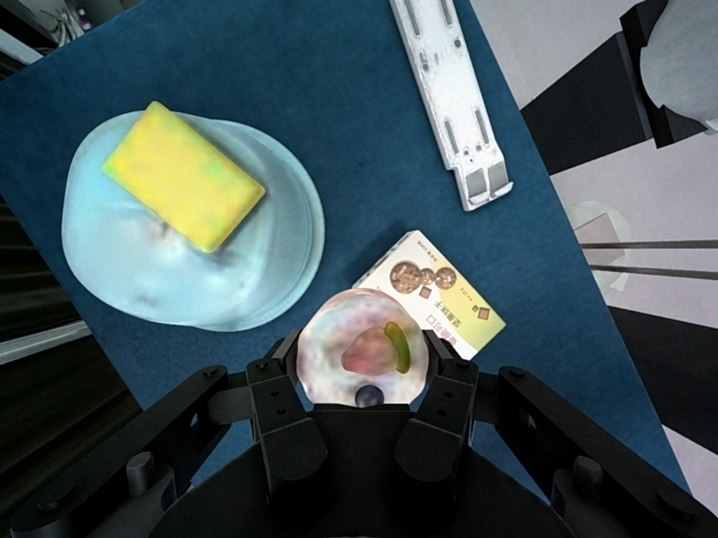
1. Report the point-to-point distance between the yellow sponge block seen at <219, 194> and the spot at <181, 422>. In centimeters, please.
17.5 cm
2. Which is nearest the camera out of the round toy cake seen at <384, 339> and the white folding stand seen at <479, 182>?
The round toy cake
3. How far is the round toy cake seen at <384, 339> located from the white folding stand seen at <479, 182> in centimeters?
26.9 cm
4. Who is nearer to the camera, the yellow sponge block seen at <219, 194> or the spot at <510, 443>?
The spot at <510, 443>
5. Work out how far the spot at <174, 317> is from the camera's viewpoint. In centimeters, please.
22.2 cm
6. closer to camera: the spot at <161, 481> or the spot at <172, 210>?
The spot at <161, 481>
